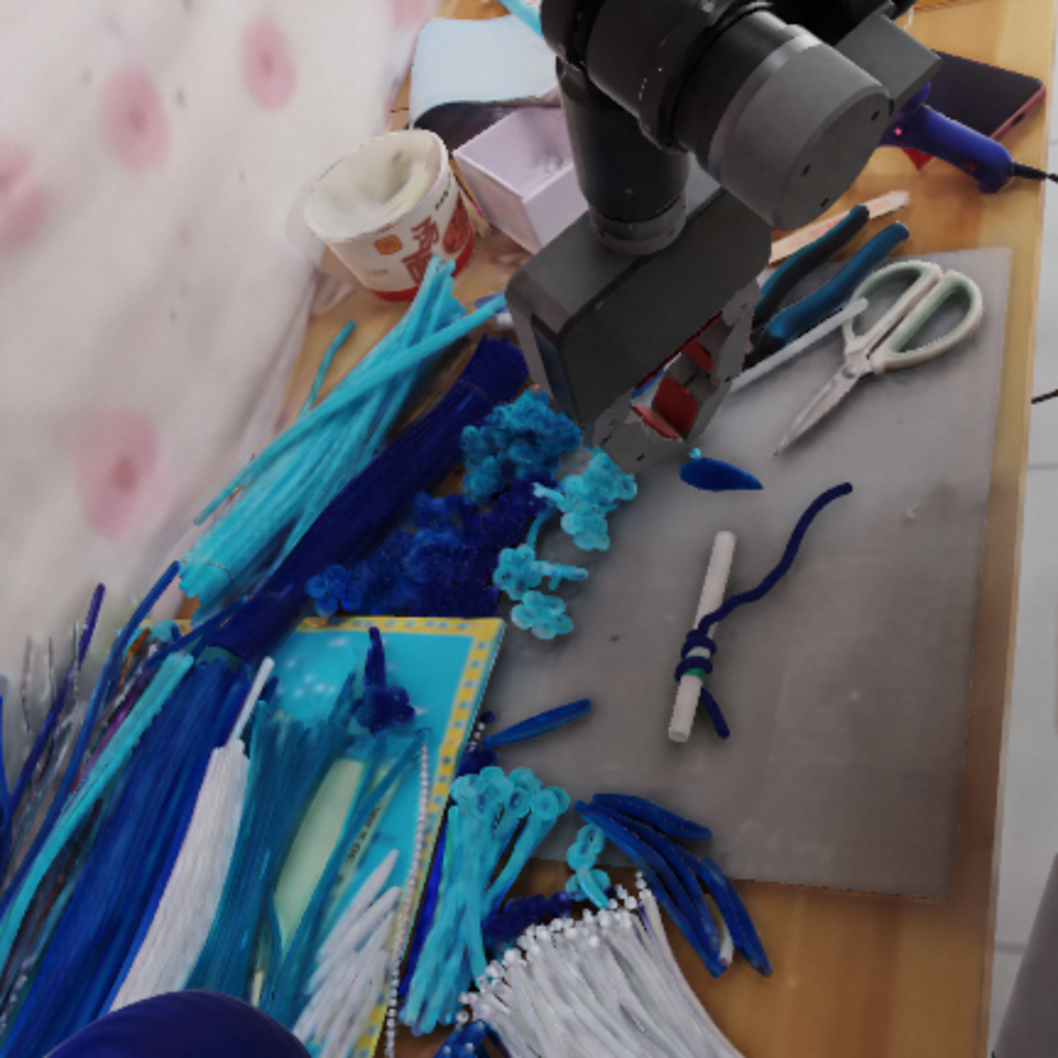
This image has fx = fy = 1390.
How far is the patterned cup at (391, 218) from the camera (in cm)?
106.2
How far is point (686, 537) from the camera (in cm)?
86.0
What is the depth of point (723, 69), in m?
0.470
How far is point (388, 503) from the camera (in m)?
0.931
